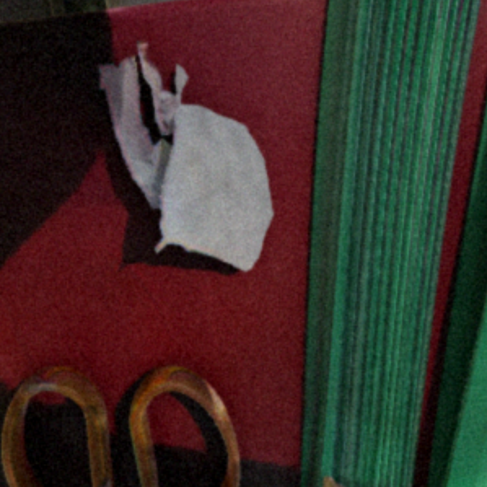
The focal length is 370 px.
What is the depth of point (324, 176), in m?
0.136
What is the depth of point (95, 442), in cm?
15.9
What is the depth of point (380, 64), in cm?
12.1
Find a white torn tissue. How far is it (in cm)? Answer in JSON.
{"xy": [201, 210], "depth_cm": 13.0}
